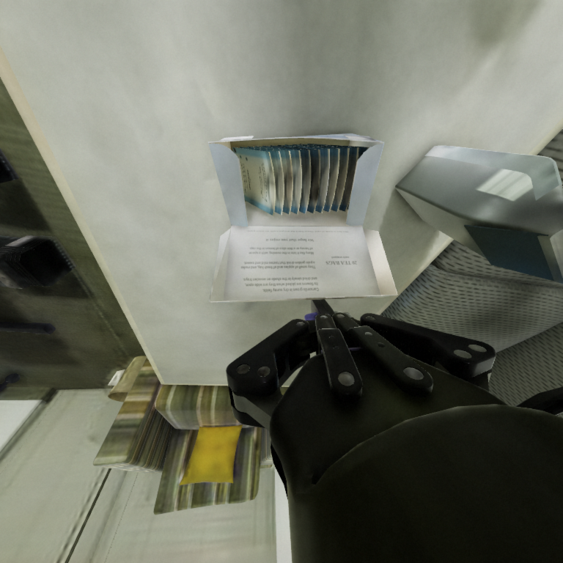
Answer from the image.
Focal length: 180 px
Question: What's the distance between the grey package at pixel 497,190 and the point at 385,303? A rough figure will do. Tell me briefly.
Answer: About 0.29 m, straight-line.

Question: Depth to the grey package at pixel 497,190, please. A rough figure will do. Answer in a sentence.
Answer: It's roughly 0.13 m from the lens.

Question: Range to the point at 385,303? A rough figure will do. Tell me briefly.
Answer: About 0.39 m.

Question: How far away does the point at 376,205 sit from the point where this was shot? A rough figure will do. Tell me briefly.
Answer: Maybe 0.24 m.

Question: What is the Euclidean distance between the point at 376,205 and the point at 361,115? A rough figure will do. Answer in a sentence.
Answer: I'd say 0.10 m.

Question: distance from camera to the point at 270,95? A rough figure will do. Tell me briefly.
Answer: Around 0.17 m.

